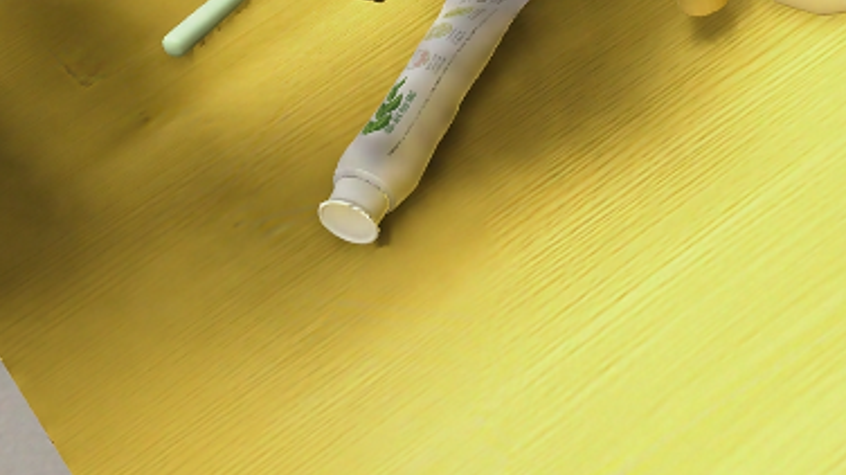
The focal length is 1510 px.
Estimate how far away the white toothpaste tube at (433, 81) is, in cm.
73.1
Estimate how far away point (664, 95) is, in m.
0.692
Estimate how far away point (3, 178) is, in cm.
82.2
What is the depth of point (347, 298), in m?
0.670
